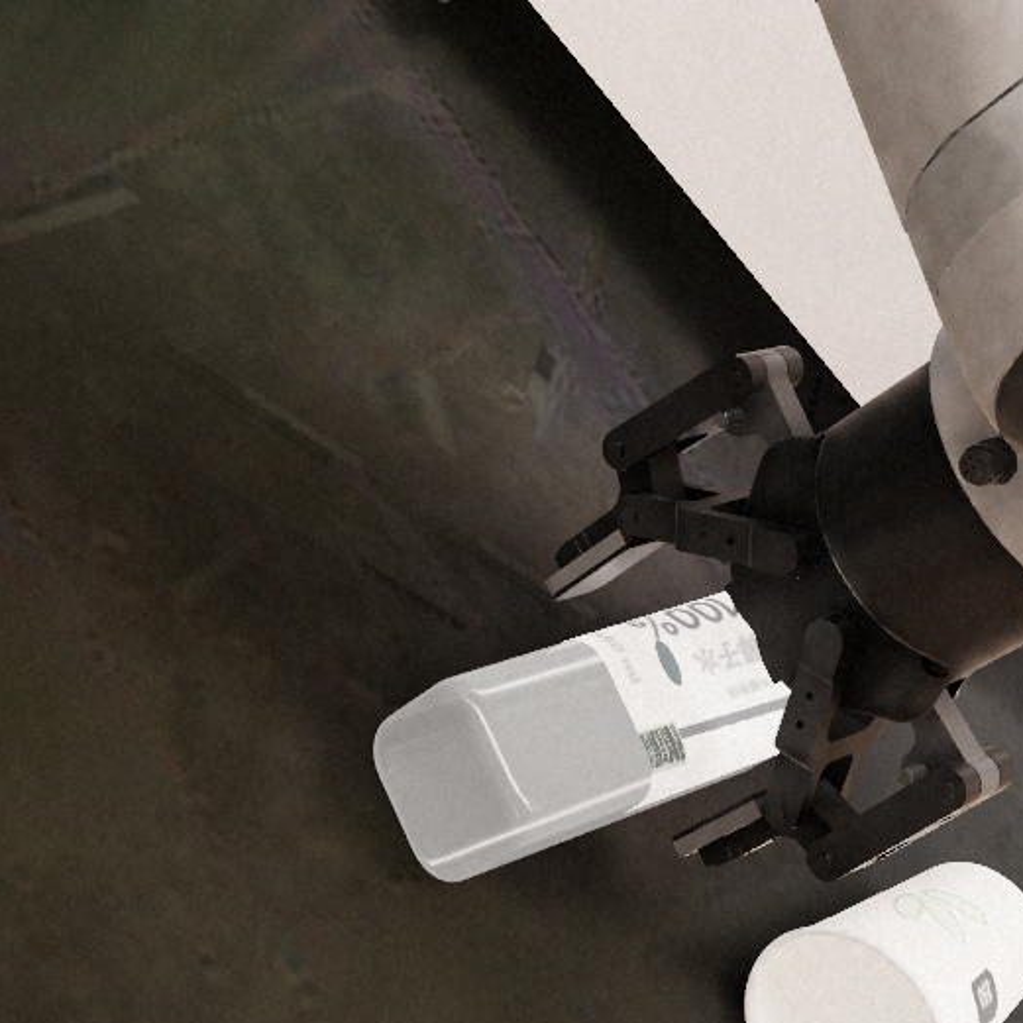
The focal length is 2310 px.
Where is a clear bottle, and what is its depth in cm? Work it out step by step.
Pixel: (660, 684)
Edges: (551, 646), (618, 820)
Apparent size = √((618 - 551)² + (820 - 646)²) = 186 px
Actual size ≈ 5.7 cm
Distance = focal length · actual size / apparent size = 2310 · 5.7 / 186 = 70.8 cm
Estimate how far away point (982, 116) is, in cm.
43.3
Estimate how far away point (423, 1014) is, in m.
0.653
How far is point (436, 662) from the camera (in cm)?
70.9
